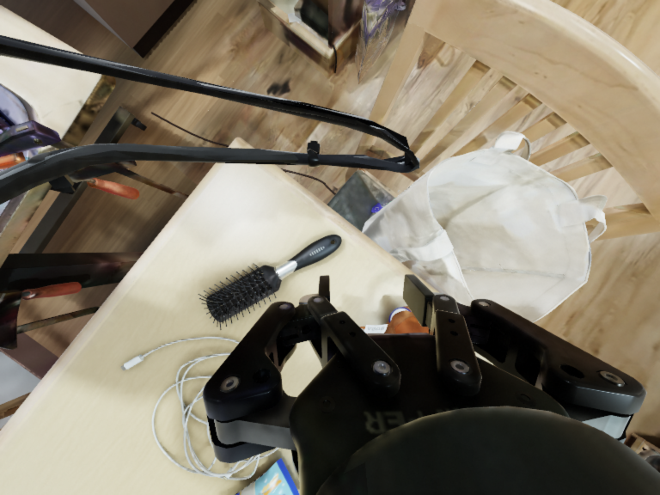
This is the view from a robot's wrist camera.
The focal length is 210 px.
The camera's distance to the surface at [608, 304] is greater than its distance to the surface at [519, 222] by 71.5cm.
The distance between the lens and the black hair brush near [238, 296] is 31.3cm.
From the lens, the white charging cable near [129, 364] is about 31.7cm away.
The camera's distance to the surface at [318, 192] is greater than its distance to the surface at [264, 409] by 103.1cm.
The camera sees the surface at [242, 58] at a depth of 109.8cm.
